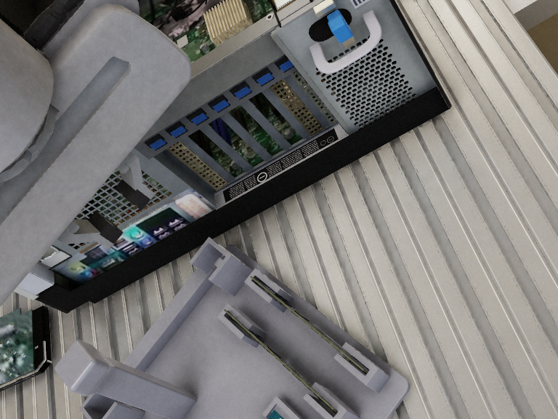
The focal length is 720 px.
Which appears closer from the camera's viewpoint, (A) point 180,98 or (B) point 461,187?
(A) point 180,98

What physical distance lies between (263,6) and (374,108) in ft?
0.742

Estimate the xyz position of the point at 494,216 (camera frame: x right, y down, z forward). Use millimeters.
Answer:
(168, 5, 563)

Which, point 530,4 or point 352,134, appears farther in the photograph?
point 530,4

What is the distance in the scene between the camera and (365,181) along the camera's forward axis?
0.637 m

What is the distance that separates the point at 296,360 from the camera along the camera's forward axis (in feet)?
1.894

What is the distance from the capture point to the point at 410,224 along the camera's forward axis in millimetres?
588

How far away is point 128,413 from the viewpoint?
24.10 inches

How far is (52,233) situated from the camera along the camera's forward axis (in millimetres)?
423

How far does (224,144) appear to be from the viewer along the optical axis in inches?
24.44

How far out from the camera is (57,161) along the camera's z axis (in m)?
0.404

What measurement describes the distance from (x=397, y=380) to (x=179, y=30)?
1.555ft

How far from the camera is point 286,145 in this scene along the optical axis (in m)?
0.641

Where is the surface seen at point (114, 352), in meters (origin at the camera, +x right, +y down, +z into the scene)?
(-0.158, 0.137, 0.692)

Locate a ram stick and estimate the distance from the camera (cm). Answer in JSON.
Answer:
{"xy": [267, 349], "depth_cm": 55.8}

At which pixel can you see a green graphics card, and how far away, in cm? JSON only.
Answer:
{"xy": [21, 346], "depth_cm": 72.6}

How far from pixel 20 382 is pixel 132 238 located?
0.651 feet

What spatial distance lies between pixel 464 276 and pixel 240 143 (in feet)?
0.819
